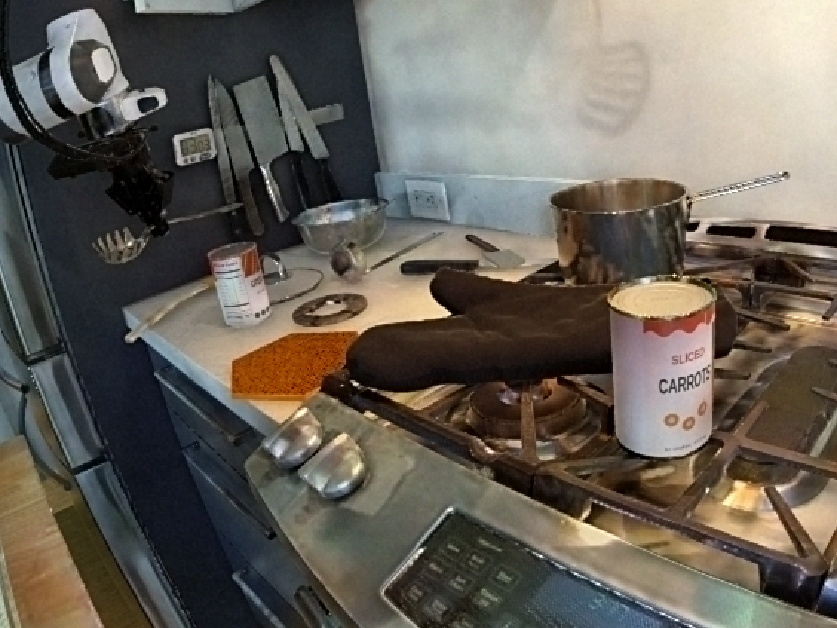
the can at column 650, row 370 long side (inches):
5.3
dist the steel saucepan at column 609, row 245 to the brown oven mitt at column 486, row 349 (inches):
8.5
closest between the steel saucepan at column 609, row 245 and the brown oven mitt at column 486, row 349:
brown oven mitt
